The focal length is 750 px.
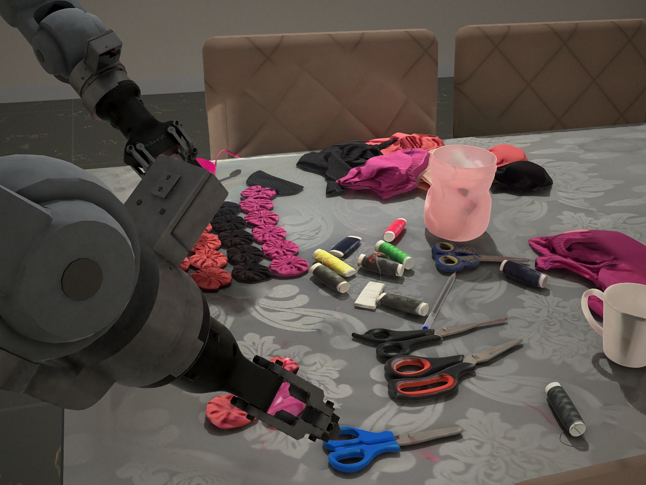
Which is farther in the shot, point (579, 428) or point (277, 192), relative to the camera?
point (277, 192)

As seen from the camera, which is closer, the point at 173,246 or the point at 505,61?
the point at 173,246

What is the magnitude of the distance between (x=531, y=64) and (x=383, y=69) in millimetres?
314

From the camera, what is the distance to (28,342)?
33.0cm

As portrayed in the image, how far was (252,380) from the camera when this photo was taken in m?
0.482

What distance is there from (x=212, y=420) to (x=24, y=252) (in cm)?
42.7

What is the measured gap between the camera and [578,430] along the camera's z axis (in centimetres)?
70.5

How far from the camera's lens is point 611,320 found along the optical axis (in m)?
0.783

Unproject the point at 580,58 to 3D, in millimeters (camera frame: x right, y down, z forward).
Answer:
(515, -368, 1511)

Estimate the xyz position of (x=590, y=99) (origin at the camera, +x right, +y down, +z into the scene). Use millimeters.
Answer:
(548, -292, 1546)

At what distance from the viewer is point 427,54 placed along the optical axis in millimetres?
1411

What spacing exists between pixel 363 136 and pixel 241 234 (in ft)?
1.532

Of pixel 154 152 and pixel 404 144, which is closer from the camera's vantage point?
pixel 154 152

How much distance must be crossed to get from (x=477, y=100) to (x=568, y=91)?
0.668 ft

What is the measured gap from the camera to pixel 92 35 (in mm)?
1041

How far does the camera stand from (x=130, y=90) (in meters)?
1.036

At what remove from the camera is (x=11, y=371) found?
32.8 centimetres
